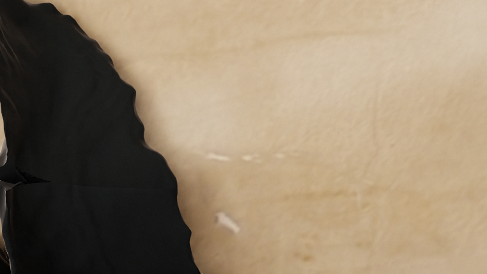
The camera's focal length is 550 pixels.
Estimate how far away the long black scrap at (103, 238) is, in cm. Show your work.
Actual size ≈ 4.4 cm
Opposite edges: (6, 251), (189, 227)
Size in the image = √((189 − 6)² + (251 − 227)²) = 185 px
Distance = focal length × actual size ÷ size in the image = 550 × 4.4 ÷ 185 = 13.1 cm
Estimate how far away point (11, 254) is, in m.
0.12
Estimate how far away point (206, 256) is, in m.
0.17
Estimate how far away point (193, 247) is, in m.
0.17
